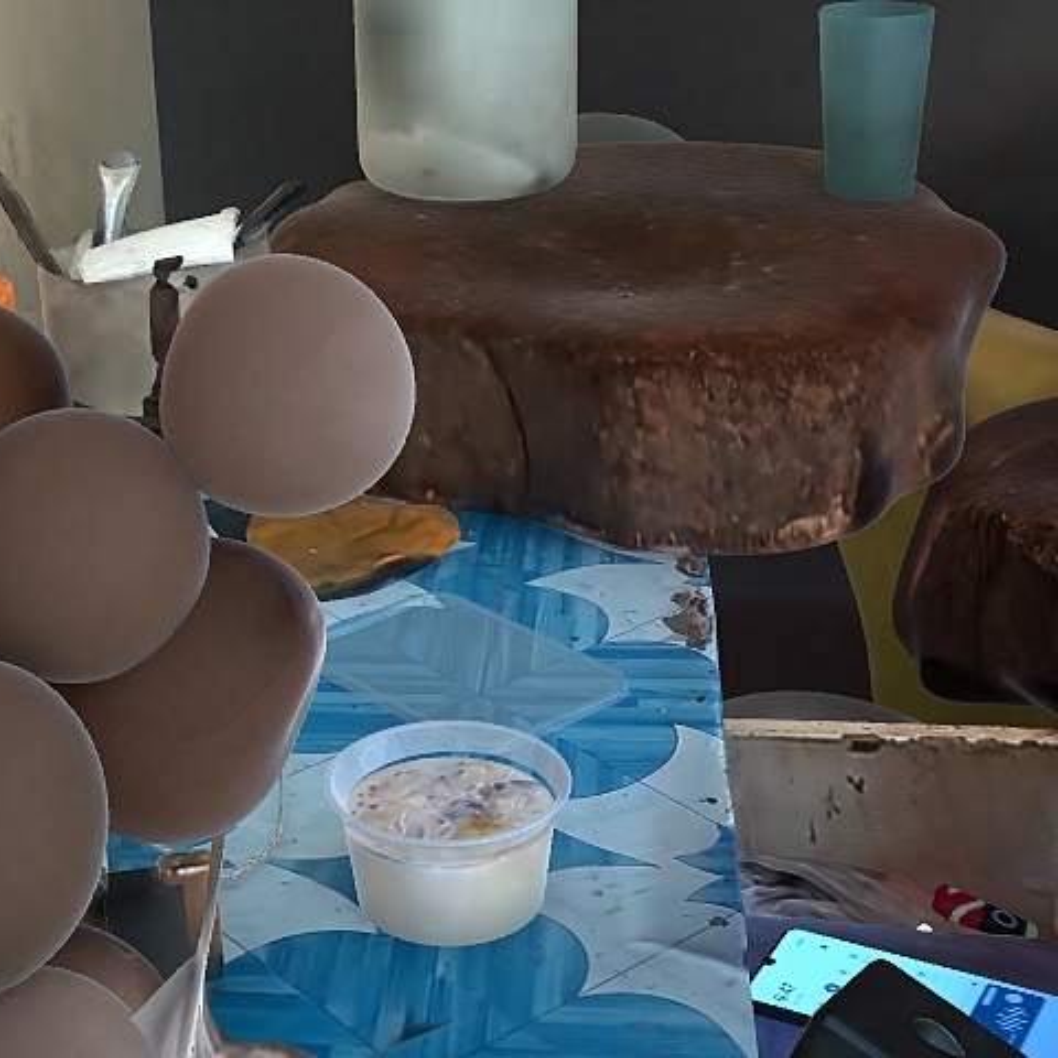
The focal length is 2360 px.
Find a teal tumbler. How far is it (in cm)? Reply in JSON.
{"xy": [871, 87], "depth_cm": 156.6}
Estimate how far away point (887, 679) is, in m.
2.100
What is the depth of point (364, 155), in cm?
165.7
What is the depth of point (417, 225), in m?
1.588
